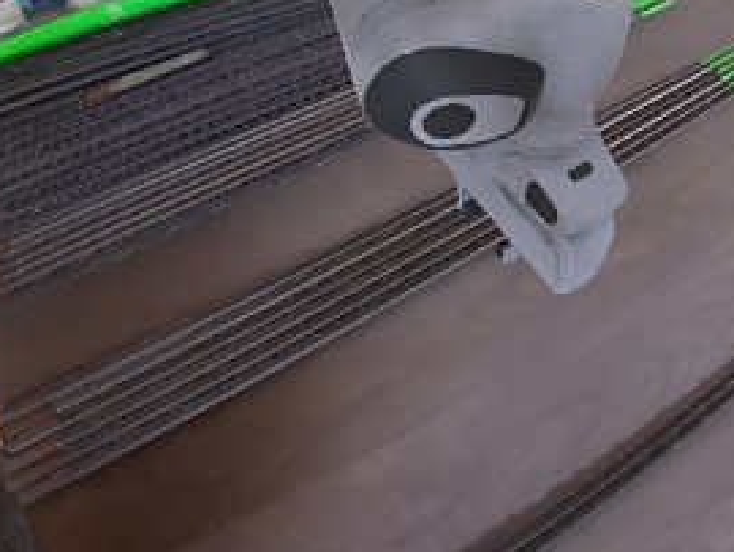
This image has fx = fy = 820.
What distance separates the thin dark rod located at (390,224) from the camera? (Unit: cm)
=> 80
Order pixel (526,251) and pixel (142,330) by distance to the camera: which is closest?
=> pixel (526,251)
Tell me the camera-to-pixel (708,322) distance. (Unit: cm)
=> 69
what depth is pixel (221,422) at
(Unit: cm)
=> 67
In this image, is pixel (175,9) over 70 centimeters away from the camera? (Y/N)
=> Y
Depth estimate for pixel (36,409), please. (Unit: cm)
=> 69
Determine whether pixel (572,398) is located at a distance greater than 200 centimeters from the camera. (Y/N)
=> N
